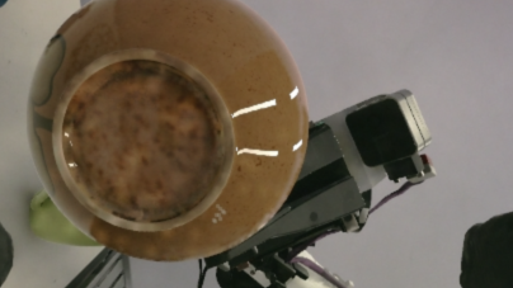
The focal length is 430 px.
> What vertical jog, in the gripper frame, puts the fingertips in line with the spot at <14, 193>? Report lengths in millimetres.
The TCP, moving up or down in the end effector's frame to center on the spot at <14, 193>, needs to go 175 millimeters down.
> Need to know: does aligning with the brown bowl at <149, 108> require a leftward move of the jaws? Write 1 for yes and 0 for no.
1
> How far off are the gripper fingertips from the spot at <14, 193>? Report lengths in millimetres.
Distance from the claw tips to the spot at <14, 193> is estimated at 448 millimeters.
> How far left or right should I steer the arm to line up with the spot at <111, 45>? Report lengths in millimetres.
With respect to the gripper tips, the lateral displacement of the spot at <111, 45> is 43 millimeters to the left.
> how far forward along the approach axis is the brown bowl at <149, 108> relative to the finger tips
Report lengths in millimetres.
Ignoring sideways offset, the brown bowl at <149, 108> is ahead of the fingertips along the tool axis by 79 millimeters.
